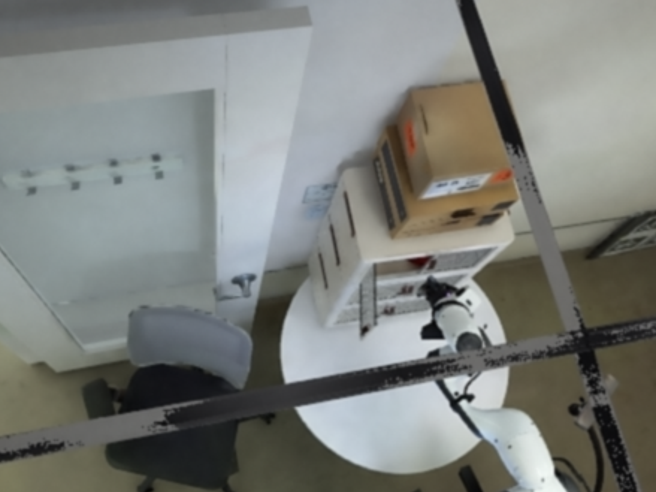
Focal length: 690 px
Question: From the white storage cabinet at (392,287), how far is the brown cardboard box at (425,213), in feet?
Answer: 1.9 feet

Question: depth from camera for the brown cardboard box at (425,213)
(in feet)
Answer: 6.0 feet

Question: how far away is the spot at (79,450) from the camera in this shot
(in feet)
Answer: 10.2 feet

